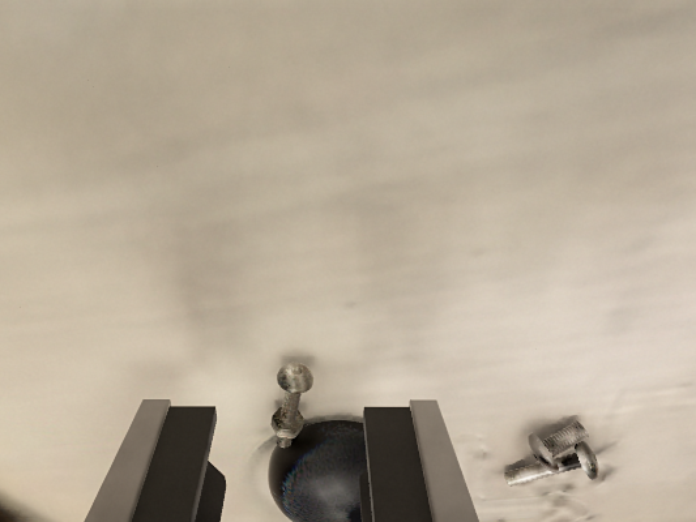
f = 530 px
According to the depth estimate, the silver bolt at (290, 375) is 10.6cm from the camera.
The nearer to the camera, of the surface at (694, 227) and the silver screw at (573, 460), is the surface at (694, 227).
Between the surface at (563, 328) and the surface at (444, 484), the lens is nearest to the surface at (444, 484).
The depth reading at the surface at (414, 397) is 11.8cm.
